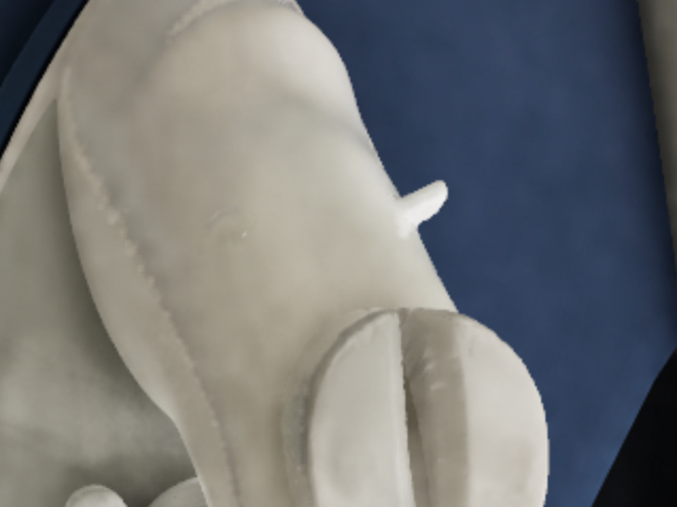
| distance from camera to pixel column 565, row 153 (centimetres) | 31.3 |
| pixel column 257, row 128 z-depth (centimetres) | 19.6 |
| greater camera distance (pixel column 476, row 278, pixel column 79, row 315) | pixel column 476, row 278 |
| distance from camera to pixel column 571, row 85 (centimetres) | 31.4 |
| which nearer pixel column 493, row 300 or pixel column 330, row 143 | pixel column 330, row 143 |
